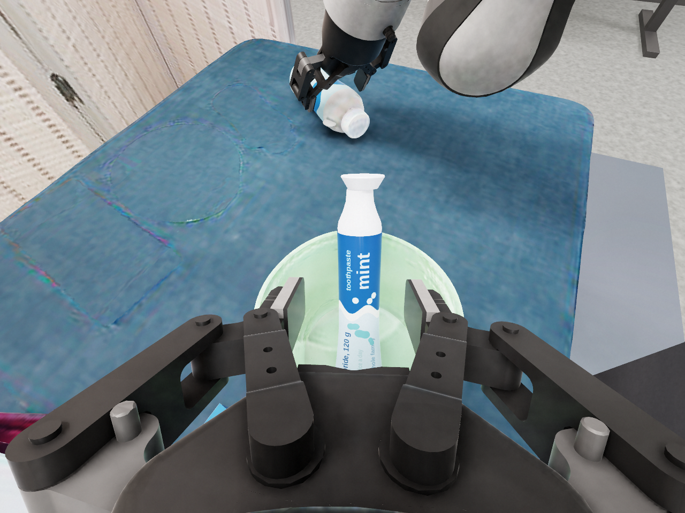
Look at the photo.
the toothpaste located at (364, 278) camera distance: 24 centimeters
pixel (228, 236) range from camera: 41 centimeters
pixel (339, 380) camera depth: 8 centimeters
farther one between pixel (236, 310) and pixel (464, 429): Pixel (236, 310)
